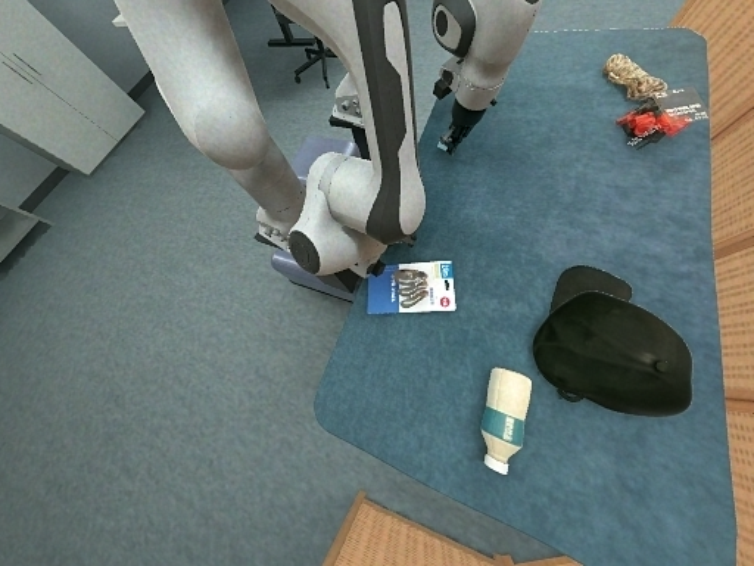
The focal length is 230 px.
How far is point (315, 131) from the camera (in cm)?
194.7
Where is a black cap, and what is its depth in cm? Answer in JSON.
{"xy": [583, 335], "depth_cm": 39.3}
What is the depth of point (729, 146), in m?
0.88
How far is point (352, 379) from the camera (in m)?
0.51
